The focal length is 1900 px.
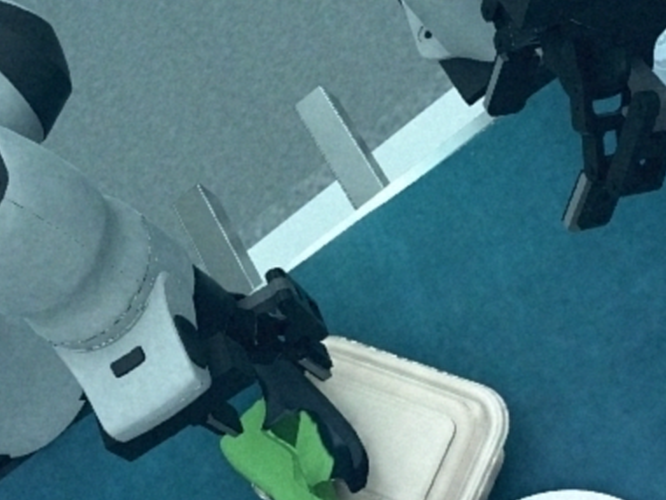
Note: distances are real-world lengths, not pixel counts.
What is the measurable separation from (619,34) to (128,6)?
6.307 ft

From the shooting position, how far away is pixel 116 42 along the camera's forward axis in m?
2.710

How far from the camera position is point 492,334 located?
131.6 cm

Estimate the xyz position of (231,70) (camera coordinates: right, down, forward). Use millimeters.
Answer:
(-138, -243, 2575)

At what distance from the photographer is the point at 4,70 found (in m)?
1.043

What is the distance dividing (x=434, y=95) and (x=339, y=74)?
154 millimetres

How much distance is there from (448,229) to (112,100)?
4.497 feet

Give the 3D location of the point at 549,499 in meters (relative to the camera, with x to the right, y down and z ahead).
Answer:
(0.139, 0.160, 1.224)

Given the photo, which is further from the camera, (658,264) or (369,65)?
(369,65)

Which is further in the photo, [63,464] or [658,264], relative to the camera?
[63,464]

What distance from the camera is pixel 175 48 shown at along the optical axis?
264.6 cm

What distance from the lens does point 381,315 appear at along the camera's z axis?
136.9 centimetres

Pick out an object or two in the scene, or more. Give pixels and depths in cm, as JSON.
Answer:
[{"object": "beige container", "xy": [497, 460], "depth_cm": 125.3}]

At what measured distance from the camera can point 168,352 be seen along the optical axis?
3.379 feet

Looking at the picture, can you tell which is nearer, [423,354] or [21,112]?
[21,112]

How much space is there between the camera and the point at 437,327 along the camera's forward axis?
4.399ft

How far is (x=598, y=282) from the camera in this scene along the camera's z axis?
129.0cm

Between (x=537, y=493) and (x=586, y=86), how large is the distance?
42.4 cm
